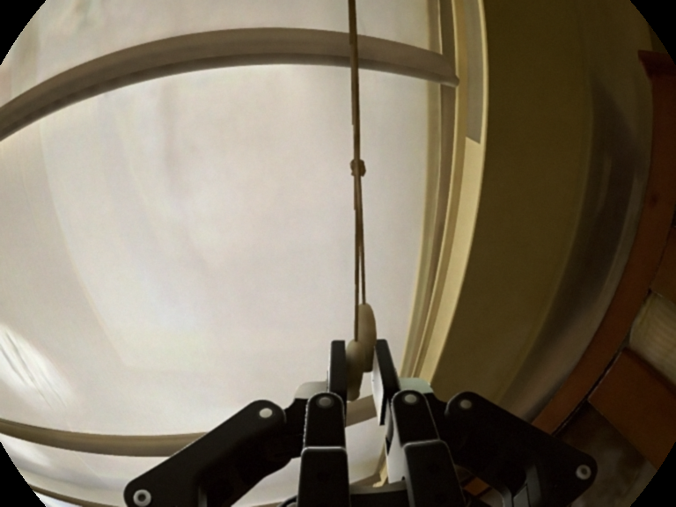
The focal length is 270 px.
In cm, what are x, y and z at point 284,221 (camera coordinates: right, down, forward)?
(-2.3, -1.4, 11.3)

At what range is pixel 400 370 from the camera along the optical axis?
7.33 inches

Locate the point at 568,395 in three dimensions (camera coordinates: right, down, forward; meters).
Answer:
(0.318, 0.196, 0.232)

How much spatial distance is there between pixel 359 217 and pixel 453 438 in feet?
0.272

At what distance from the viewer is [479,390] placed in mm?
246

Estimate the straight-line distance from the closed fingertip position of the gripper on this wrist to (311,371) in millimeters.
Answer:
47

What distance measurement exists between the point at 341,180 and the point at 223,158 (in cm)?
5.2

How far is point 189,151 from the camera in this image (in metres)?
0.087

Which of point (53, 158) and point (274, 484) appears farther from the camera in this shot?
point (274, 484)

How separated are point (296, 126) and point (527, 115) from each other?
137 millimetres

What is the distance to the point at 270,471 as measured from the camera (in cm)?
6.8

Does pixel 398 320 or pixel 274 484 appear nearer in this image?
pixel 398 320

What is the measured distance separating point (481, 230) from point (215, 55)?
6.02 inches

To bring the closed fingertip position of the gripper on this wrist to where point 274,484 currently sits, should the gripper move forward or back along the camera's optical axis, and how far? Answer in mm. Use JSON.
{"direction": "forward", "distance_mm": 87}

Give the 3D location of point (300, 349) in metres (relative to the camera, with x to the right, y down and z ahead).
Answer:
(-0.021, 0.055, 0.143)

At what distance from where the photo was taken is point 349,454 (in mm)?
222

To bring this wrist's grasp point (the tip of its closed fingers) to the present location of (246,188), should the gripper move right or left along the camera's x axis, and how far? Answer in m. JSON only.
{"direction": "left", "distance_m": 0.047}

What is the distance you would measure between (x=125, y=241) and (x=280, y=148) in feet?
0.256

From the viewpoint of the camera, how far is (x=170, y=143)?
83 mm

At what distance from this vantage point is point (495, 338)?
202 millimetres

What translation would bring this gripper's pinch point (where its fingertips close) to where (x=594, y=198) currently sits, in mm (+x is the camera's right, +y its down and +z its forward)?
(331, -123, 109)

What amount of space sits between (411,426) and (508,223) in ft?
0.448

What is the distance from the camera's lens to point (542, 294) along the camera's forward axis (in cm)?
21.0

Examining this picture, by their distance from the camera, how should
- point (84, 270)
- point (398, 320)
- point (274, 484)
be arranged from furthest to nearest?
point (274, 484) > point (398, 320) > point (84, 270)

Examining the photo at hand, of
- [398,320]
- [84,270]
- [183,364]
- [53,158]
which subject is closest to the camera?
[53,158]

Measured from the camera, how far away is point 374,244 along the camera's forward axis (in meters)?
0.134

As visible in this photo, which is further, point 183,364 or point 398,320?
point 398,320
